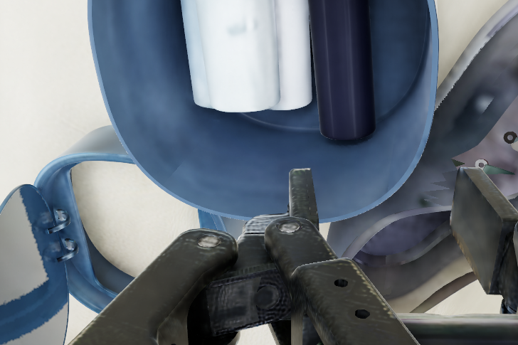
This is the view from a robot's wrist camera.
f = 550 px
how much further forward from the gripper tips to the pale cylinder at (225,22)
Round it.
0.09 m
pixel (223,65) or pixel (380,33) closer to fingers
pixel (223,65)
How much do the fingers need to go left or right to get in line with the pale cylinder at (225,22)? Round it.
left 0.06 m
Self-check: in my camera frame, up or down to aim at the pale cylinder at (225,22)?
up
The gripper should point straight at pixel (491,85). How far must it move in each in-plane direction? Round it.
right 0.06 m and up 0.02 m
If we only count the gripper's forward direction, how far is pixel (491,85) from the fingertips? Round it.
0.07 m
